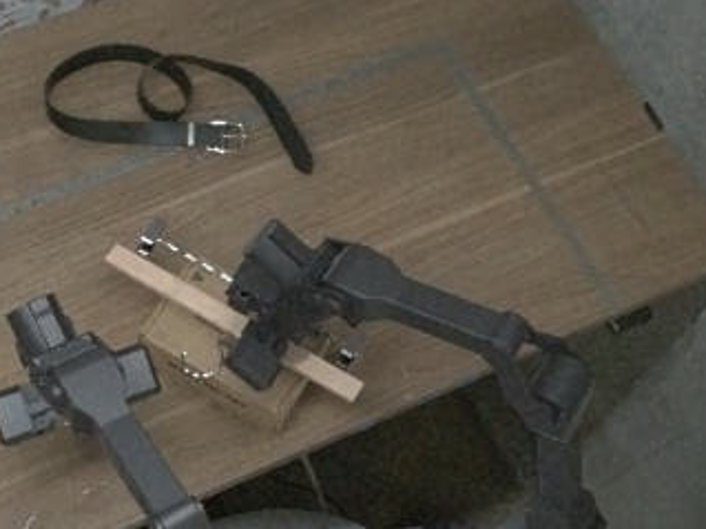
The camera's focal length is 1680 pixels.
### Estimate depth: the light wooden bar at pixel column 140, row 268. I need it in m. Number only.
2.08

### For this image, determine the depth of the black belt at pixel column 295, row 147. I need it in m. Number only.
2.32

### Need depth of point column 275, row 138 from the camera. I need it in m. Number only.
2.34

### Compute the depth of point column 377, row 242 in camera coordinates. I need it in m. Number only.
2.29

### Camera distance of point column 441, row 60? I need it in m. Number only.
2.46

